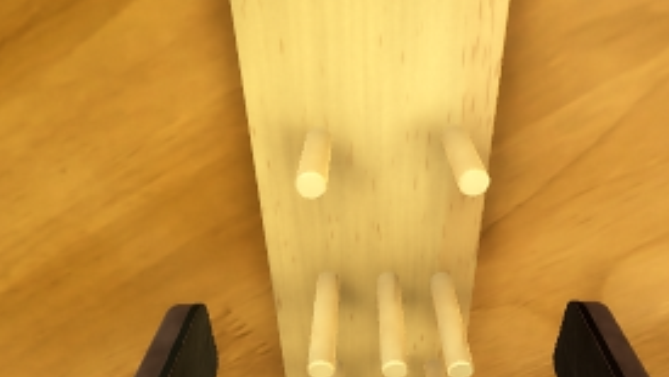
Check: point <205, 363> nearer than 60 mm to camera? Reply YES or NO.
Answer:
NO
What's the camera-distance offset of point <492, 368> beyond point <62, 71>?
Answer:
48 mm
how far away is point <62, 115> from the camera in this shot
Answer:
109 mm
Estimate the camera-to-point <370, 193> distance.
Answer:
103 mm
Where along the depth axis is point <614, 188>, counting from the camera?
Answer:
111 mm
